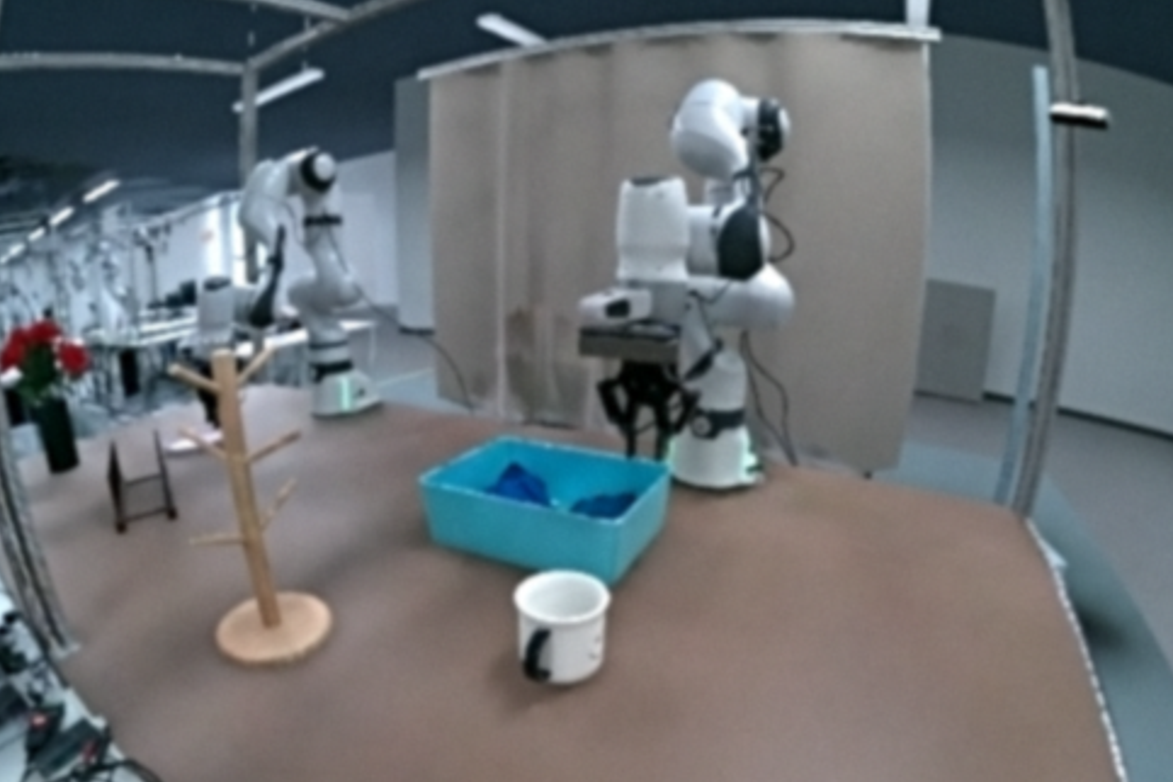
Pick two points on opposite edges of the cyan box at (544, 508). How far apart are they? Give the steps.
Real size ≈ 35.6 cm
Endpoints: (423, 488), (660, 528)
Size in pixels = sqrt((660 - 423)^2 + (528 - 488)^2) = 240 px
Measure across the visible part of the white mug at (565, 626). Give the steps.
Real size ≈ 8.4 cm
Endpoints: (520, 626), (604, 626)
Size in pixels = 604 - 520 = 84 px
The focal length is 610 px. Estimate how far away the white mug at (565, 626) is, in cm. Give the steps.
Depth = focal length * real size / size in pixels = 610 * 8.4 / 84 = 61.0 cm
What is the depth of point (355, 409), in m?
1.573
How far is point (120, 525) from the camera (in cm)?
89.3
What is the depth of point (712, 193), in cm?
98.3
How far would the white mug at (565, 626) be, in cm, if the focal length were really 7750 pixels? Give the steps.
Depth = focal length * real size / size in pixels = 7750 * 8.4 / 84 = 775.0 cm
